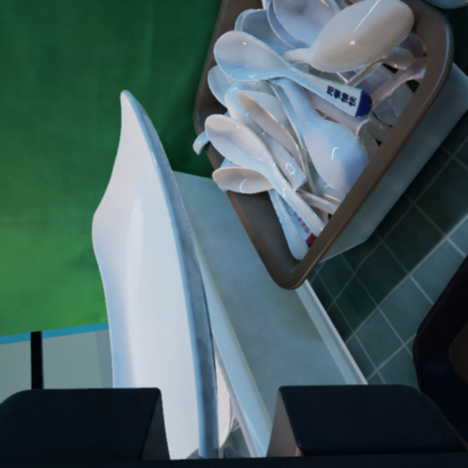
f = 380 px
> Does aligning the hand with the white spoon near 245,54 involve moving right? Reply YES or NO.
YES
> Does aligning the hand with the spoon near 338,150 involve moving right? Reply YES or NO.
YES
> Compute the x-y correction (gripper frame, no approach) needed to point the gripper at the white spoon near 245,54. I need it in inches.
right: 1.2; up: 6.6
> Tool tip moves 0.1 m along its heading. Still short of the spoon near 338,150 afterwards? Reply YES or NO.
YES
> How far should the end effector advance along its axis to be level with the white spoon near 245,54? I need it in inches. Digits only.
10.7
